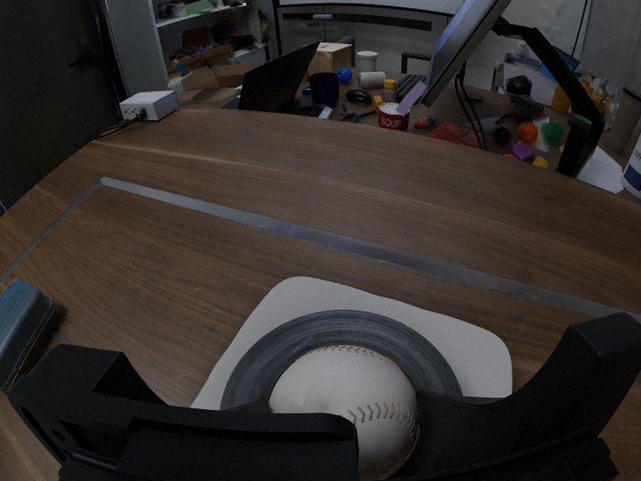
Hey, which is nearer the camera, the laptop @ (275, 78) or the dark blue mug @ (325, 96)?
Answer:
the laptop
Camera-to-tumbler @ (628, 123) range? A rough figure will do.
Answer:
62 centimeters
Depth to the blue box @ (31, 357), please. A rough figure will do.
Answer:
22 centimeters
How far into the scene is the white power outlet box @ (142, 104), counting from the camera? A rough figure will do.
Answer:
59 centimeters
Distance of the blue box @ (31, 357) relative to the laptop @ (275, 78)? A rough figure will do.
Answer:
69 centimeters
How far off is the spot at pixel (100, 297) from whoever took this picture? A rough figure will do.
Answer:
29 centimeters
Which is the far one, the spot at pixel (633, 190) or the spot at pixel (231, 249)?
Answer:
the spot at pixel (633, 190)
